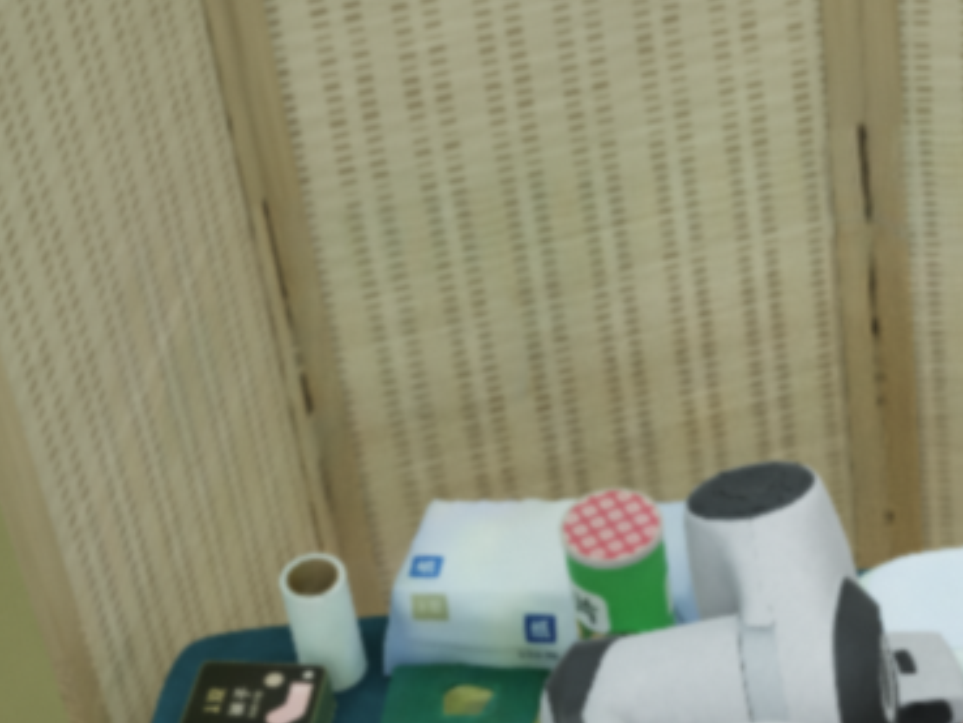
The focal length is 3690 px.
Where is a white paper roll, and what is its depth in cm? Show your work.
Position in the image: (330, 606)
Endpoints: (307, 556), (341, 691)
Size in pixels = √((341 − 307)² + (691 − 556)²) = 139 px
Real size ≈ 10.5 cm
Distance from the camera = focal length × real size / size in pixels = 3690 × 10.5 / 139 = 278.7 cm
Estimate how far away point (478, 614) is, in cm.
259.6
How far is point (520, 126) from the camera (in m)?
2.94
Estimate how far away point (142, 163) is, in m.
2.66
